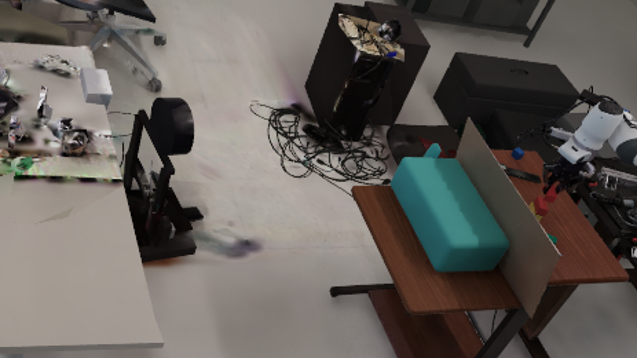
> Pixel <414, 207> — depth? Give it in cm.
About 239 centimetres
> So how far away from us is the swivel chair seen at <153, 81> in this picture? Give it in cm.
About 352 centimetres
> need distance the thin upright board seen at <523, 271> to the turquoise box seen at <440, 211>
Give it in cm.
About 30 centimetres
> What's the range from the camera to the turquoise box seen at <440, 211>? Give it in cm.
About 231 centimetres
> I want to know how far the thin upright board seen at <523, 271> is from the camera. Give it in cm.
About 226 centimetres
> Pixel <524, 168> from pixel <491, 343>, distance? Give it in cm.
About 62 centimetres
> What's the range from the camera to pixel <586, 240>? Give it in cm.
About 242 centimetres
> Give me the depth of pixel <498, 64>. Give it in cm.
About 416 centimetres
